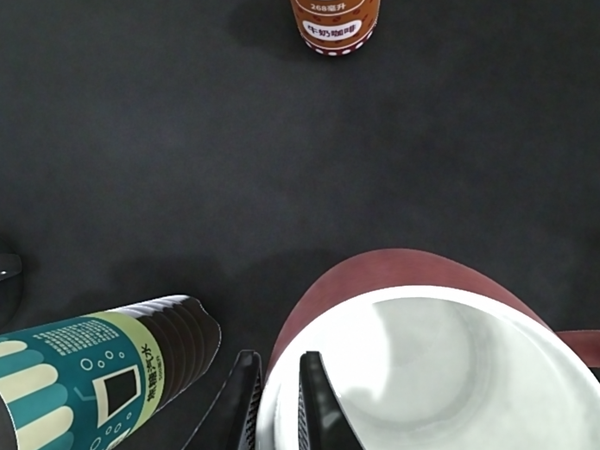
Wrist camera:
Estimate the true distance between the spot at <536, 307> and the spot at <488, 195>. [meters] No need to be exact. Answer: 0.08 m
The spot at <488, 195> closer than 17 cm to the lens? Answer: no
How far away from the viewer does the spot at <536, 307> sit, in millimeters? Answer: 219 mm
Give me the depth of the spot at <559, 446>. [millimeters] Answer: 92 mm
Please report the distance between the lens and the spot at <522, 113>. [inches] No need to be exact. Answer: 9 in
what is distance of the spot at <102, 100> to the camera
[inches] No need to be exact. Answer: 11 in
